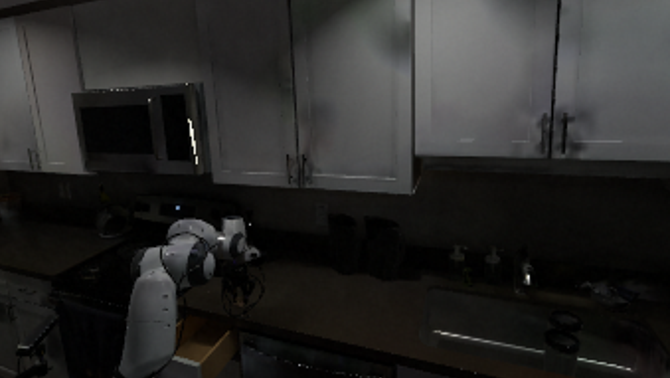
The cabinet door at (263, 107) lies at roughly 162 centimetres from the camera.
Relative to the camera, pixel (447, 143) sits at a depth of 144 centimetres.
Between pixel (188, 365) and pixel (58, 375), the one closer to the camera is pixel (188, 365).
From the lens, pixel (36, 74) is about 198 centimetres away.
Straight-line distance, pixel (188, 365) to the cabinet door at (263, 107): 102 centimetres.
